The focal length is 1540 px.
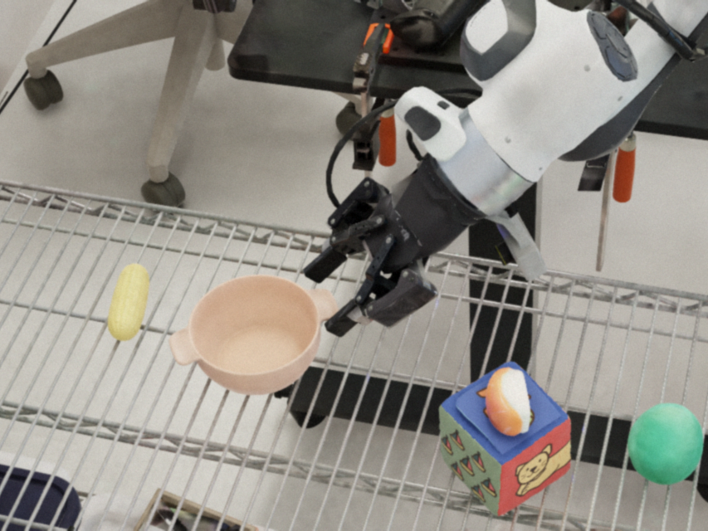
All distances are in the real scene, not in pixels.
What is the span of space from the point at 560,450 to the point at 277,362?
0.28m

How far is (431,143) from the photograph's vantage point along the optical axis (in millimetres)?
1308

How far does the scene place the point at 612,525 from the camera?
1286 millimetres

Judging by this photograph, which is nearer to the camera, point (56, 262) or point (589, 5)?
point (56, 262)

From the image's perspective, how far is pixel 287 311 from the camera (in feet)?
4.72

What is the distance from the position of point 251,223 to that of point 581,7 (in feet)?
1.45

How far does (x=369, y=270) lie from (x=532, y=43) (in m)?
0.24

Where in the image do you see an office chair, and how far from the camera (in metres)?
(191, 26), 2.628 metres

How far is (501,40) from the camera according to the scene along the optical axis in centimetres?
131.2

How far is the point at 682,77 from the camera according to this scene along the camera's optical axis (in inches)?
63.21

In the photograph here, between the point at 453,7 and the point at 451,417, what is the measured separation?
21.02 inches

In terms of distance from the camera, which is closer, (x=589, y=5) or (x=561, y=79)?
(x=561, y=79)

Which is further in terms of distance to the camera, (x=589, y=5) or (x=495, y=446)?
(x=589, y=5)

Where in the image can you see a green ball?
[675, 451]

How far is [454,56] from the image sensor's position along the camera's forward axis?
1.63 meters

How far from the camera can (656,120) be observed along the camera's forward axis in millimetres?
1563

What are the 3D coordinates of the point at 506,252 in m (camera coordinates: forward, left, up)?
(1.372, -0.136, 0.011)

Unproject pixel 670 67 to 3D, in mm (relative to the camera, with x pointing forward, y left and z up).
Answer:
(1384, -283, 177)

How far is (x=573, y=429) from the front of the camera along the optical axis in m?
2.14

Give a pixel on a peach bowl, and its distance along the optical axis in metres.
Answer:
(236,330), 1.445 metres
